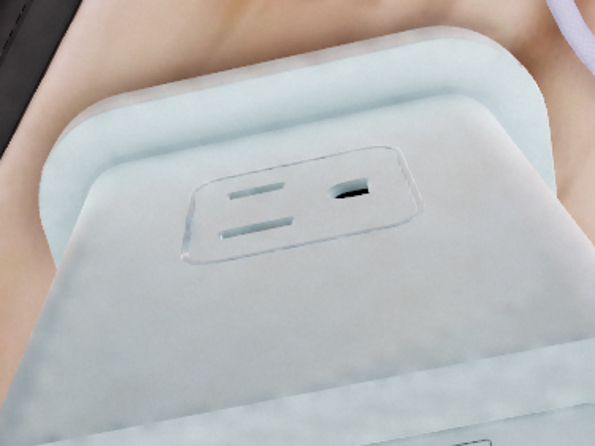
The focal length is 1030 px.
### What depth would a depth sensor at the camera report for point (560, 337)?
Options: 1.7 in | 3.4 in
3.4 in

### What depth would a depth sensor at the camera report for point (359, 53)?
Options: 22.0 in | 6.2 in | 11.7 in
6.2 in

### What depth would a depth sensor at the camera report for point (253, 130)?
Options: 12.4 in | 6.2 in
6.2 in

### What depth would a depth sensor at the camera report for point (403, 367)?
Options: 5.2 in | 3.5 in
3.5 in

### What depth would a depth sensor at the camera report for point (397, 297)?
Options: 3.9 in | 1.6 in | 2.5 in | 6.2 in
3.9 in

